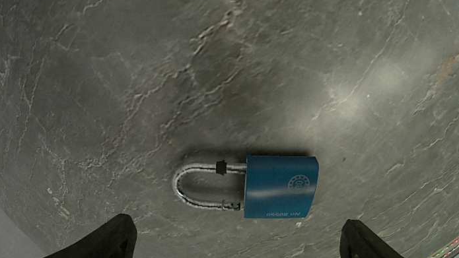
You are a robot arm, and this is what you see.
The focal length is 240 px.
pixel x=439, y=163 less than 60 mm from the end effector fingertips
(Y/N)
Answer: N
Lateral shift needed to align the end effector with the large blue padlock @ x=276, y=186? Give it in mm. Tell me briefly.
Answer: 18 mm to the right, more or less.
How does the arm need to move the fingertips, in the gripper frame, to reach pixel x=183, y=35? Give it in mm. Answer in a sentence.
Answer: Move 23 mm to the left, 76 mm up and 37 mm forward.
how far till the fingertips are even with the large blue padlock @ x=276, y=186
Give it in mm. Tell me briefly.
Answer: The large blue padlock @ x=276, y=186: 24 mm.
